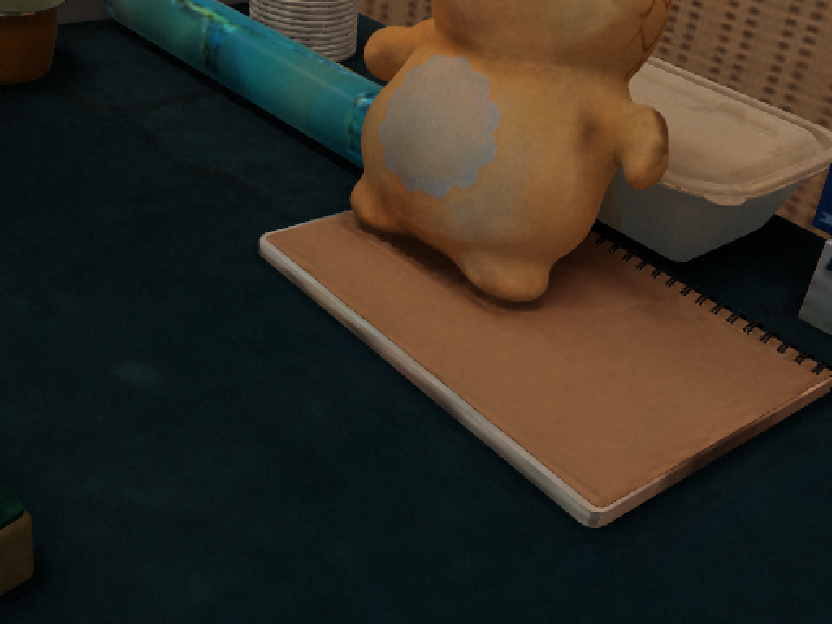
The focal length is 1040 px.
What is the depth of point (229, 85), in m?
0.62
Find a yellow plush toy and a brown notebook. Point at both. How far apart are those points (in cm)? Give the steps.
Yellow plush toy: at (489, 78), depth ≈ 42.4 cm
Brown notebook: at (538, 382), depth ≈ 41.0 cm
Gap across the image ≈ 12.4 cm
Depth gap = 42.4 - 41.0 = 1.4 cm
Straight-line distance = sqrt(gap across the image^2 + depth gap^2) = sqrt(12.4^2 + 1.4^2) = 12.5 cm
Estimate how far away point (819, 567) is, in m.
0.35
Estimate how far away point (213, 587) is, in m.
0.32
